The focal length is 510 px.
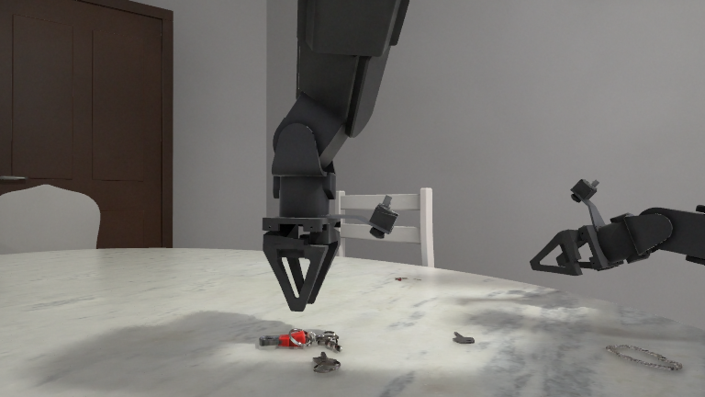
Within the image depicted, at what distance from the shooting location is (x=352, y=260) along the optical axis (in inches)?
56.32

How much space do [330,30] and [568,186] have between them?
1.84 metres

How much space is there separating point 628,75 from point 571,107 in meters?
0.23

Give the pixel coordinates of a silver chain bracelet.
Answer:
(680,367)

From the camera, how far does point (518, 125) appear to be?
219.6 cm

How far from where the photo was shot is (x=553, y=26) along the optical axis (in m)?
2.08

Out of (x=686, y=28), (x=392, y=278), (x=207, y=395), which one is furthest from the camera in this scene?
(x=686, y=28)

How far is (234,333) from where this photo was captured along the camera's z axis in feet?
2.06

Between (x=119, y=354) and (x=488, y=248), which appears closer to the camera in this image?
(x=119, y=354)

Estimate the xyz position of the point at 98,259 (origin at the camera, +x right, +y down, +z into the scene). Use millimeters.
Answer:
(-727, 175, 1465)

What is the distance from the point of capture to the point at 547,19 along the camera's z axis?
82.44 inches

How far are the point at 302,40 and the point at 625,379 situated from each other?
0.42m

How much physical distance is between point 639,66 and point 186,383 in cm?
190.8

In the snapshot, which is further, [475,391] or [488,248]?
[488,248]

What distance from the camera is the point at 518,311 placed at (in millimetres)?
749

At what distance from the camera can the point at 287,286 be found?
55.0 cm

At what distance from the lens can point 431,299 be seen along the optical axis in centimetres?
85.1

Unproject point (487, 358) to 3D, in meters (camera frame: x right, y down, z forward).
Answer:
(0.138, 0.164, 0.523)
